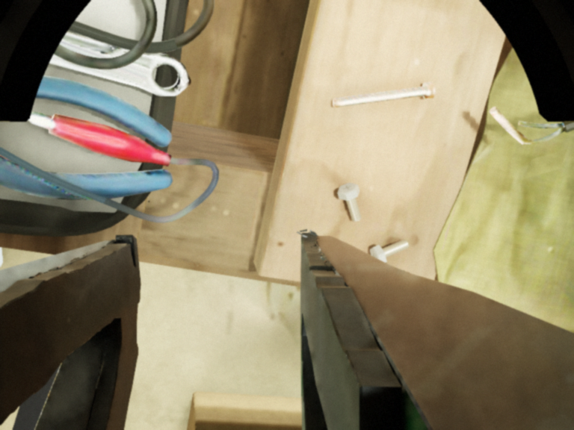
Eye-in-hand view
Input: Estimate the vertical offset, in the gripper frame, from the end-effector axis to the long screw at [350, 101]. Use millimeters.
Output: down 45
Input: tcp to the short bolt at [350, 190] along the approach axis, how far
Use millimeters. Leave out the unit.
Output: 209
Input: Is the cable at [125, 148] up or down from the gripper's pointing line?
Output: down
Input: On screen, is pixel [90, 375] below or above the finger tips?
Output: Below.
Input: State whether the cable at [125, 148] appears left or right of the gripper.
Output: left
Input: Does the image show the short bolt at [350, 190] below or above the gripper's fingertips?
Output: Above.
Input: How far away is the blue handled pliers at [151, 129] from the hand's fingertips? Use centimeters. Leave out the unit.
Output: 19.0
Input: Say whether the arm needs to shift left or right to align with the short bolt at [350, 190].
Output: right
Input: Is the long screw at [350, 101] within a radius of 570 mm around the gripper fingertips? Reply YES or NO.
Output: YES.
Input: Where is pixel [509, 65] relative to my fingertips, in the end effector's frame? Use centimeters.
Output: right 12.6; down 3.9; forward 26.0
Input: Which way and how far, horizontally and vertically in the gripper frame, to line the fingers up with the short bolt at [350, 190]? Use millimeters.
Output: right 41; down 86
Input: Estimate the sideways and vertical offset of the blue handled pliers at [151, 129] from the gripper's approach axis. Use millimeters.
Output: left 46; down 44
